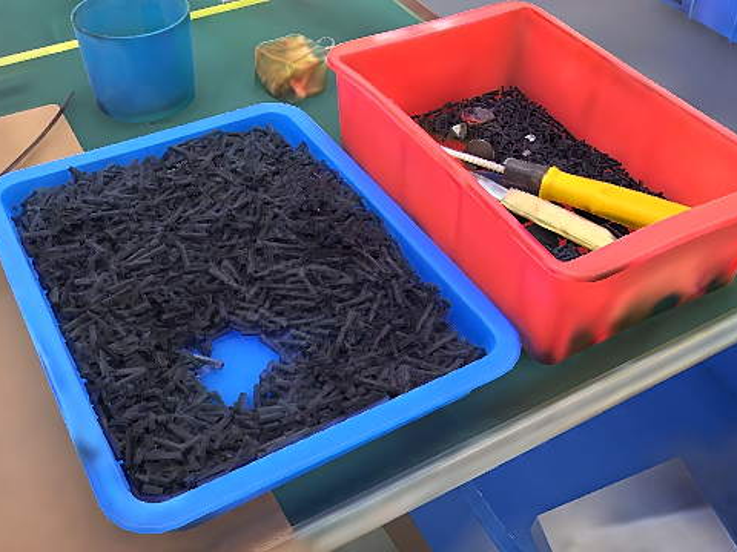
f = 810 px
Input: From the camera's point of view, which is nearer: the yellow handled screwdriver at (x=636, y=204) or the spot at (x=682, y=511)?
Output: The yellow handled screwdriver at (x=636, y=204).
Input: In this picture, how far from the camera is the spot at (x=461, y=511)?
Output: About 32.7 inches.
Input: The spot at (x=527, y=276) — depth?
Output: About 13.0 inches.
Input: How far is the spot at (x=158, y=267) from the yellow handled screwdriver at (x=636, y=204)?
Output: About 8.7 inches.
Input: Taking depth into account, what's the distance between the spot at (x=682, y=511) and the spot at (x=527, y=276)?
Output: About 30.5 inches.
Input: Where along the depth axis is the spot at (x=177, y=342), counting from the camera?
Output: About 13.2 inches.
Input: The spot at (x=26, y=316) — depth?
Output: About 12.6 inches.
